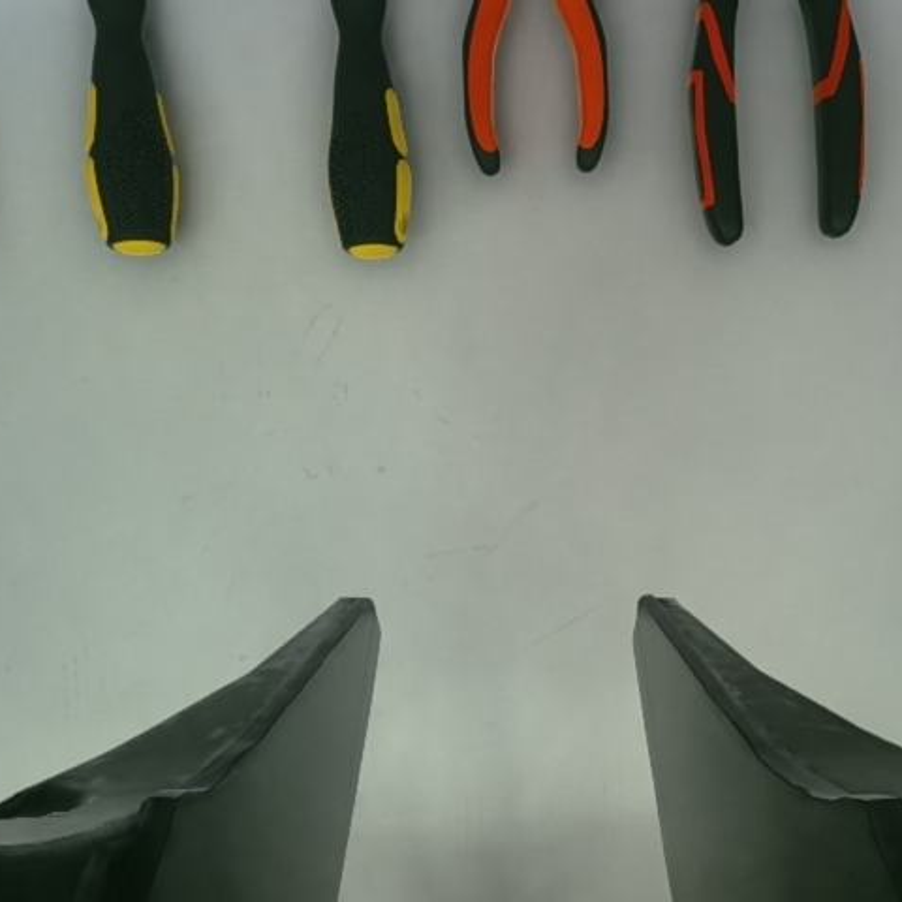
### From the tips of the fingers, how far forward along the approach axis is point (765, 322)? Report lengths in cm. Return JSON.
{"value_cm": 20}

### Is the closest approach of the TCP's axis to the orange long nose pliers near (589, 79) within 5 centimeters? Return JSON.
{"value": true}

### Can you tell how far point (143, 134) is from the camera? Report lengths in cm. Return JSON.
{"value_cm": 31}

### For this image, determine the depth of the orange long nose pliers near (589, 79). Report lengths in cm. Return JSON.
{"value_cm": 32}

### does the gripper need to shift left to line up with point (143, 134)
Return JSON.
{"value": true}

